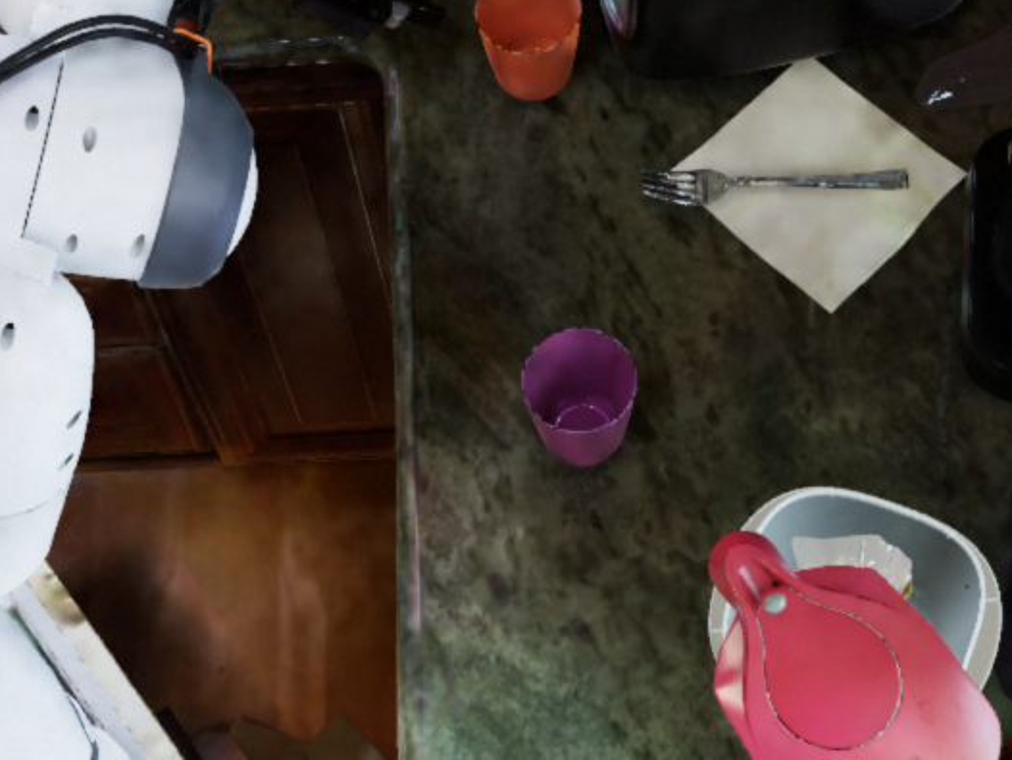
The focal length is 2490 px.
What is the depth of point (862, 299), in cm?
174.5
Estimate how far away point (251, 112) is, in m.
1.972
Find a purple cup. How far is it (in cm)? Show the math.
Location: (589, 403)
Edge pixels: (579, 329), (579, 465)
Apparent size = 465 - 329 = 136 px
Actual size ≈ 9.5 cm
Distance = focal length × actual size / apparent size = 2490 × 9.5 / 136 = 173.9 cm
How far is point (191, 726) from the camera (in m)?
2.606
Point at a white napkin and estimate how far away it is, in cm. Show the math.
Location: (866, 220)
Edge pixels: (744, 107), (898, 247)
Apparent size = √((898 - 744)² + (247 - 107)²) = 208 px
Actual size ≈ 15.6 cm
Distance = focal length × actual size / apparent size = 2490 × 15.6 / 208 = 186.8 cm
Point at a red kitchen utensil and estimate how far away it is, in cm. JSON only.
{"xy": [826, 710], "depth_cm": 151.2}
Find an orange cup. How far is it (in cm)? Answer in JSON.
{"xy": [516, 37], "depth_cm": 185.9}
